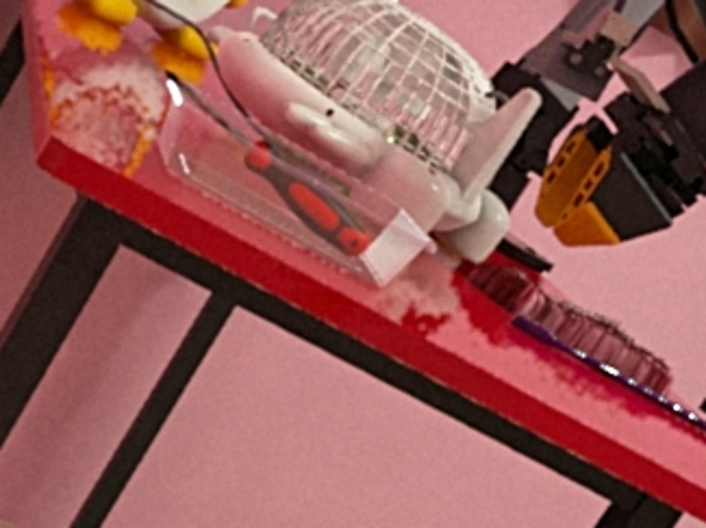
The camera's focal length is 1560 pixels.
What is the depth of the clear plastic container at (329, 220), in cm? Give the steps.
Real span ≈ 16.3 cm
Opposite edges: (165, 119), (410, 259)
Span in pixels = √((410 - 165)² + (259 - 119)²) = 282 px
Distance = focal length · real span / span in pixels = 1560 · 16.3 / 282 = 90.2 cm
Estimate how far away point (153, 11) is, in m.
1.489
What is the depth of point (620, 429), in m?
0.928
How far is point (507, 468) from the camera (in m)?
2.265
